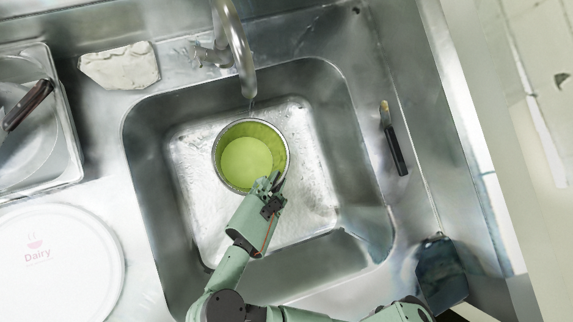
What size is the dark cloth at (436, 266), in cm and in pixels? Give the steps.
True size ≈ 14.4 cm
Opposite edges: (428, 243), (452, 306)
Size in the image = √((452 − 428)² + (306 − 243)²) = 67 px
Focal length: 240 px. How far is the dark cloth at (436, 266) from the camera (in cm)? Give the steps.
Distance from the camera = focal length × true size ÷ size in the image = 240 × 14.4 ÷ 67 = 51.6 cm
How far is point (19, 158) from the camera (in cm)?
47.7
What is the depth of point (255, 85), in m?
0.37
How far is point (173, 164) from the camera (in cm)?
75.0
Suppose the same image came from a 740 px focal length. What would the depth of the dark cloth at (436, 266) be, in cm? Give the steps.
Distance from the camera = focal length × true size ÷ size in the image = 740 × 14.4 ÷ 67 = 159.0 cm
